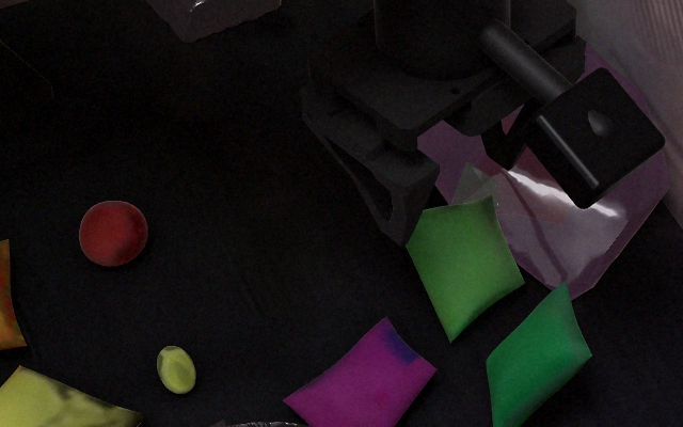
What's the 3D distance the spot at (650, 38) to the spot at (344, 64)? (in m)
roughly 0.201m
So how far away from us is the light green packet at (482, 258) in this picture? (in m)
roughly 1.128m
Work out how far the magenta packet at (391, 389) is from the camera's viewpoint. (in m)
roughly 1.090m
How much distance separates the camera from the red ball at (104, 226)? (in m)
roughly 1.159m
dist the light green packet at (482, 258) to the spot at (261, 173)? (in m)
roughly 0.143m
